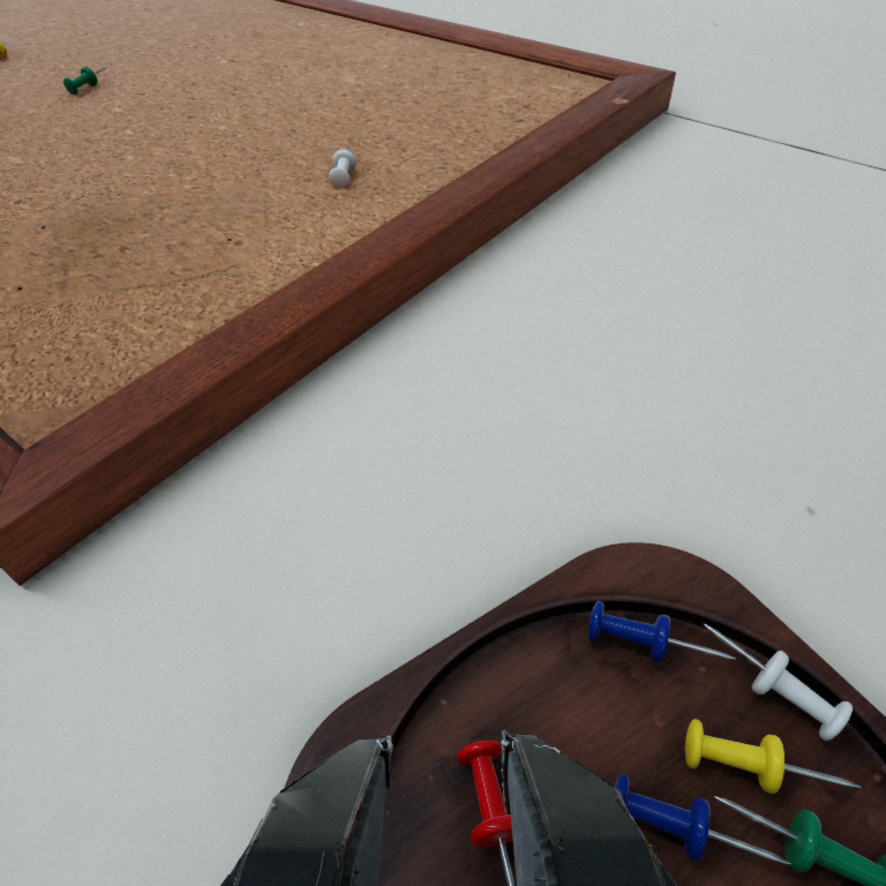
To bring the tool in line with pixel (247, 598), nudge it left.
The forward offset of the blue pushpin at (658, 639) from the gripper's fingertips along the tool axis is 1 inch.
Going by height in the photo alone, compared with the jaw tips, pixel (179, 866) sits lower.
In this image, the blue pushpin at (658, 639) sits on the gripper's right.
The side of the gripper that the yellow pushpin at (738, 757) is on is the right.
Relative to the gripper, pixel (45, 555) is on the left.
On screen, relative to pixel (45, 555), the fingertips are lower.
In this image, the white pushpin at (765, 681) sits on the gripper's right.
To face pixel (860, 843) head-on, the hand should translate 2 inches to the right and 1 inch down.
